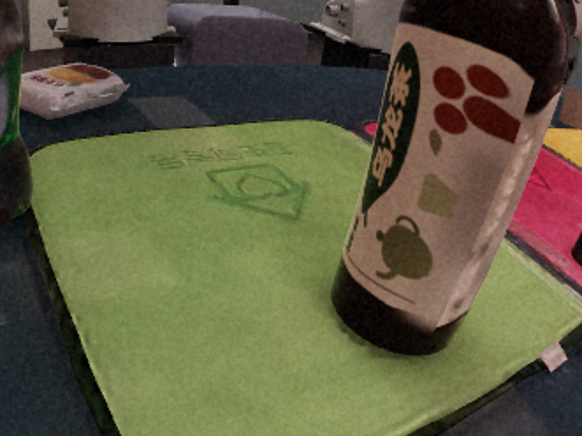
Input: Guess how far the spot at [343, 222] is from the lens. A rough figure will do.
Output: ~0.31 meters
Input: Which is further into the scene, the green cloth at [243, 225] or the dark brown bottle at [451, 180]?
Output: the green cloth
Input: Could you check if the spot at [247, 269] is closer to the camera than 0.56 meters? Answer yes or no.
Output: yes
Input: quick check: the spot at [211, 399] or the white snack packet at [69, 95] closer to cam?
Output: the spot at [211, 399]
